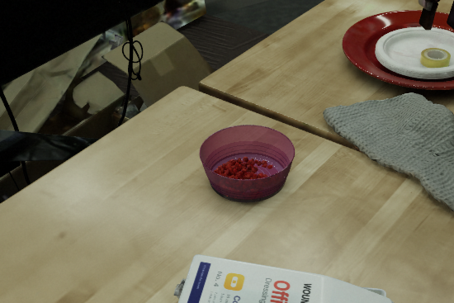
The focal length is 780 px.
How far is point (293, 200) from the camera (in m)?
0.96
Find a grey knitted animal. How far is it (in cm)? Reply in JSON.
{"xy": [443, 161], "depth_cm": 100.4}
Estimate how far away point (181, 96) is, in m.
1.16
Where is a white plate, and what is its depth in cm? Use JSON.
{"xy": [396, 46], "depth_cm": 125.0}
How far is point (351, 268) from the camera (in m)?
0.86
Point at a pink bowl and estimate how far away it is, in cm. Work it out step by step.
Pixel: (277, 150)
Opposite edges: (202, 163), (291, 163)
Size in the image = 291 − 202 = 89 px
Actual size ≈ 11.3 cm
Depth = focal length × actual size ÷ size in the image = 780 × 11.3 ÷ 89 = 99.0 cm
